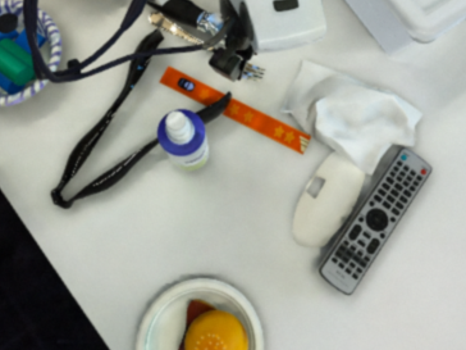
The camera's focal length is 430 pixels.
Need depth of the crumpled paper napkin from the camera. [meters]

0.59

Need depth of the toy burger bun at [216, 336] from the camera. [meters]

0.50

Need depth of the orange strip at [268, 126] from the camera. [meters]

0.59

